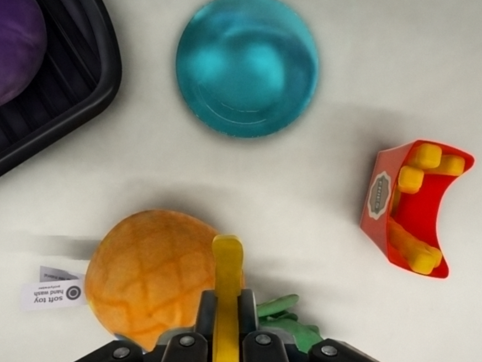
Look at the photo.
the teal plate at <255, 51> left or right of hand ... Right.
fingertip offset to the fry at <403, 245> ... 0.104 m right, 0.009 m up, 0.065 m forward.
jaw tips to the teal plate forward along the gripper's axis ... 0.125 m.
